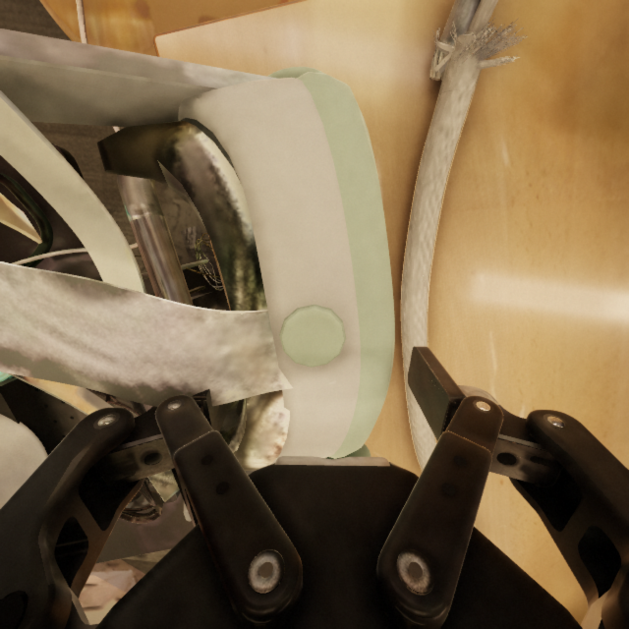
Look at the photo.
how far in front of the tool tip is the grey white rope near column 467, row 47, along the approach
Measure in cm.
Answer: about 5.3 cm
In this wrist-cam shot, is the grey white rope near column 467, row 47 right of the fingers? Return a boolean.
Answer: true
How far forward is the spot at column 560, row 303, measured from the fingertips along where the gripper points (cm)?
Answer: about 5.9 cm
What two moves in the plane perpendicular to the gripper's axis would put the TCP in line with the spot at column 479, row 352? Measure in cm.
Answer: right 12.2 cm and down 3.5 cm
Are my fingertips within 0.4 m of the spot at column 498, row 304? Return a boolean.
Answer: true
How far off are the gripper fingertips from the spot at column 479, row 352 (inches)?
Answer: about 5.4 in
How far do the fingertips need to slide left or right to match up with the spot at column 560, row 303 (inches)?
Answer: right 6.9 in
